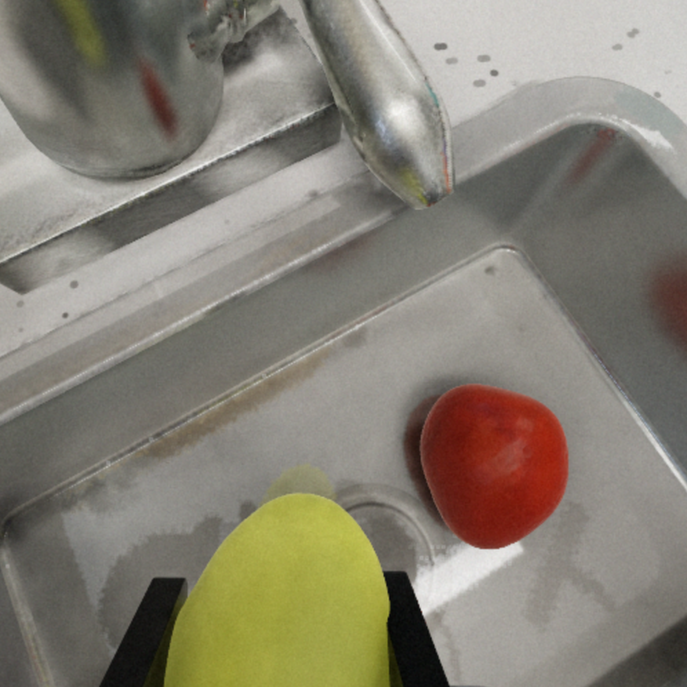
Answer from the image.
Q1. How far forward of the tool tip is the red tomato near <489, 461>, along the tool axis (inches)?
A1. 1.4 in

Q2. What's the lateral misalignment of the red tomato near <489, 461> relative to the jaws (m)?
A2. Right: 0.055 m

